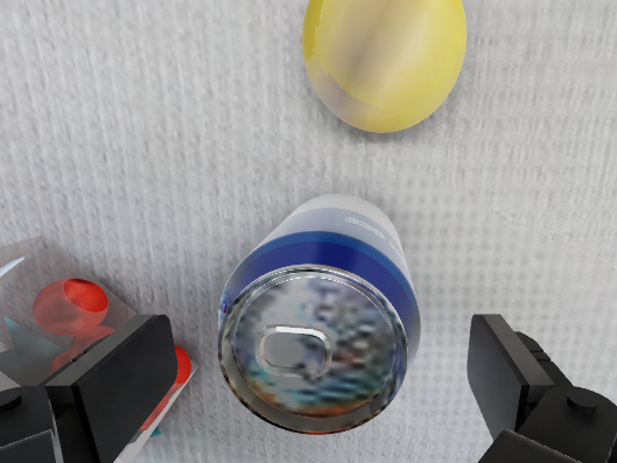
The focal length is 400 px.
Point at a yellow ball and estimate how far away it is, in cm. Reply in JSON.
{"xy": [404, 15], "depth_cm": 12.9}
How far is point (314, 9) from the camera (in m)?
0.139
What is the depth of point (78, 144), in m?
0.200
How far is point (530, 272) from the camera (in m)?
0.223
